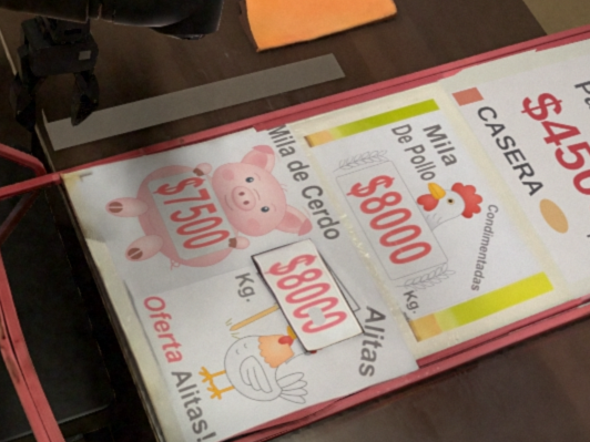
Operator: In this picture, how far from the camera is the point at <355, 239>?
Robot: 1.39 metres
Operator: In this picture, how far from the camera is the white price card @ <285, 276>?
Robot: 1.34 metres
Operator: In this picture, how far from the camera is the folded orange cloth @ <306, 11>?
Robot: 1.61 metres
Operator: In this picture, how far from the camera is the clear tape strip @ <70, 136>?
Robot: 1.46 metres
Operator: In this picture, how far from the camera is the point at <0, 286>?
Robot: 1.31 metres
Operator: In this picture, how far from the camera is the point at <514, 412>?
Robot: 1.29 metres
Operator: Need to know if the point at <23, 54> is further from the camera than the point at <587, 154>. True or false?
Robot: false
